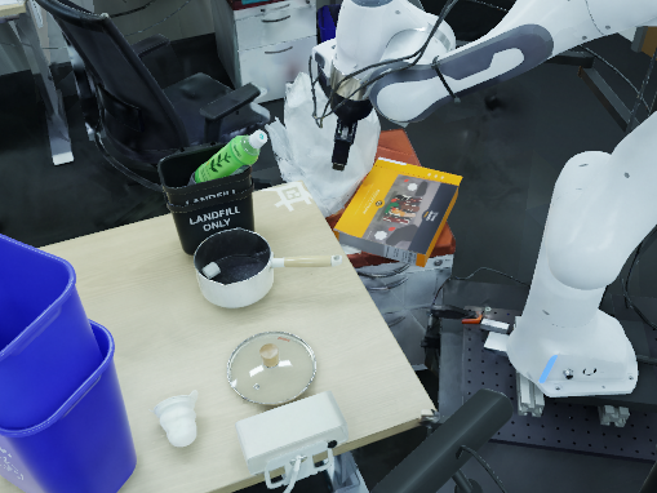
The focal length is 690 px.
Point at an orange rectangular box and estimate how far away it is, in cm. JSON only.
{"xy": [400, 218], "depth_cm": 183.5}
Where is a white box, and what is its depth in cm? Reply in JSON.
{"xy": [284, 435], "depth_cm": 114.6}
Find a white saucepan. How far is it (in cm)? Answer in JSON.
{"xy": [245, 269], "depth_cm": 151.7}
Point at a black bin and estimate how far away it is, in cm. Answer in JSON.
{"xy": [180, 164], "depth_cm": 151.1}
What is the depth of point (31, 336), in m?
0.843
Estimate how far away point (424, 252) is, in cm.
173.4
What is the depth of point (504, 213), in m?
2.735
